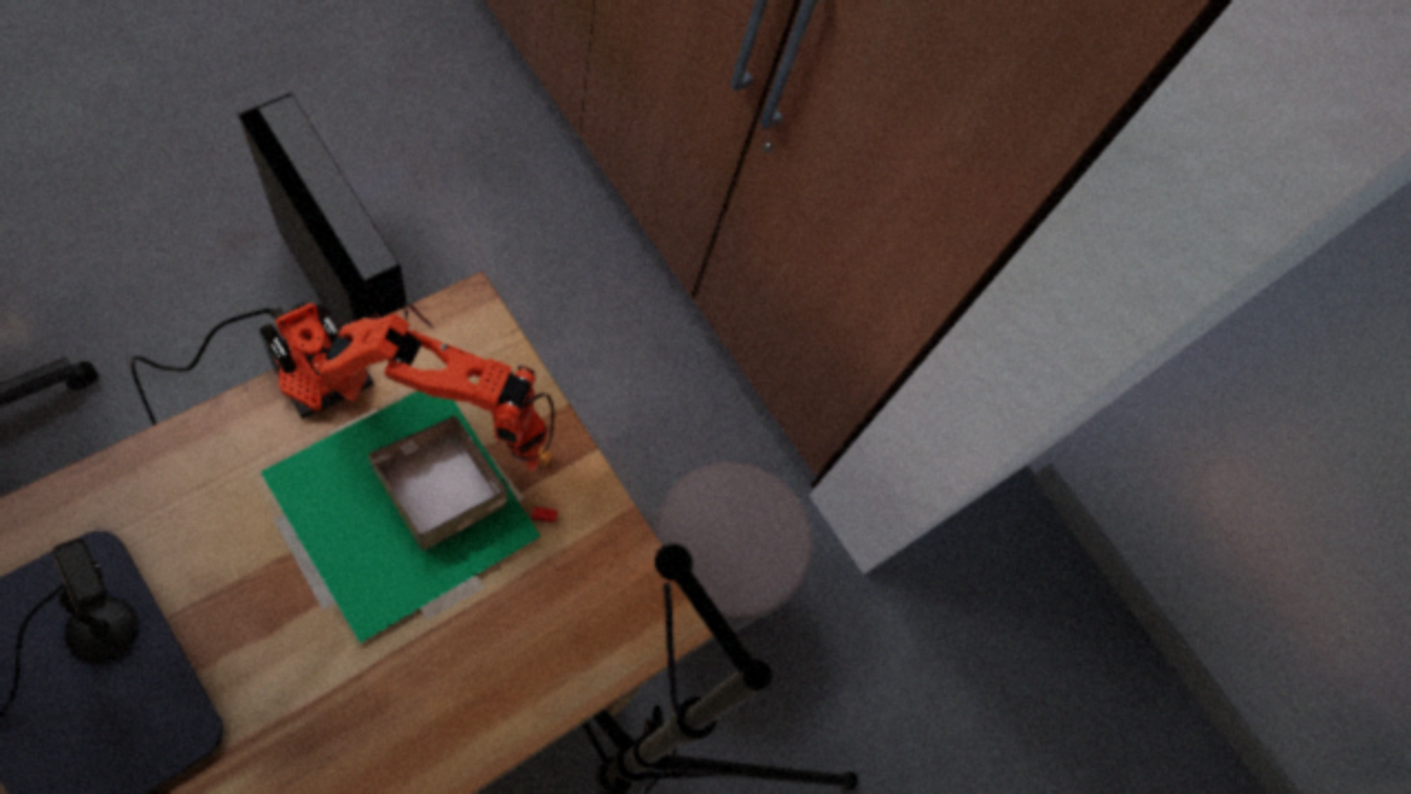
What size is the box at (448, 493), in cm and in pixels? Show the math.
Real size ≈ 13.2 cm
Opposite edges: (414, 434), (467, 526)
Size in the image = √((467 - 414)² + (526 - 434)²) = 106 px
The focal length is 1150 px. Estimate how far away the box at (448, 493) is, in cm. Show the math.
Depth = focal length · real size / size in the image = 1150 · 13.2 / 106 = 143.2 cm
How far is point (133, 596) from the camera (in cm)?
133.9
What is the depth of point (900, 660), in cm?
223.8
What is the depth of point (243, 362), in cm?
223.9
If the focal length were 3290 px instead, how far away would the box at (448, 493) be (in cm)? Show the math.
Depth = focal length · real size / size in the image = 3290 · 13.2 / 106 = 409.7 cm
